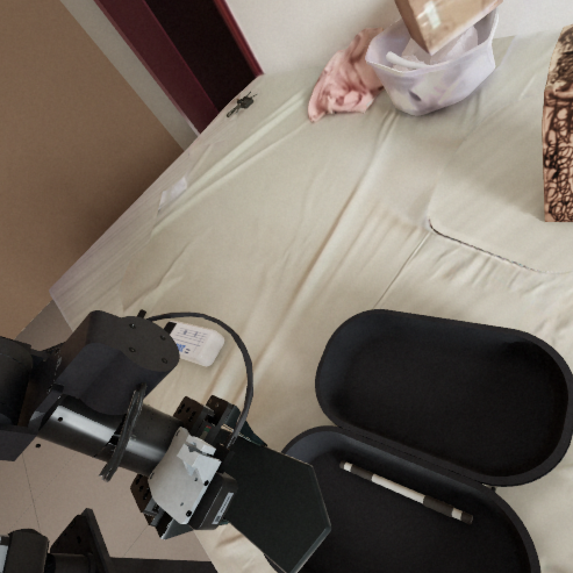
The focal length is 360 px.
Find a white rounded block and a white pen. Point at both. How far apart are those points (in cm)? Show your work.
White rounded block: at (198, 345), depth: about 68.3 cm
White pen: at (450, 513), depth: about 38.3 cm
Difference across the image: about 39.9 cm
Depth difference = 68.3 - 38.3 = 30.0 cm
Distance = sqrt(difference across the image^2 + depth difference^2) = sqrt(39.9^2 + 30.0^2) = 49.9 cm
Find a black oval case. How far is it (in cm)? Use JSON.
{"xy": [443, 389], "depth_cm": 45.8}
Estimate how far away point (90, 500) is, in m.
1.38
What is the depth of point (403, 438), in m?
0.45
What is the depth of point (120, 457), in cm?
27.3
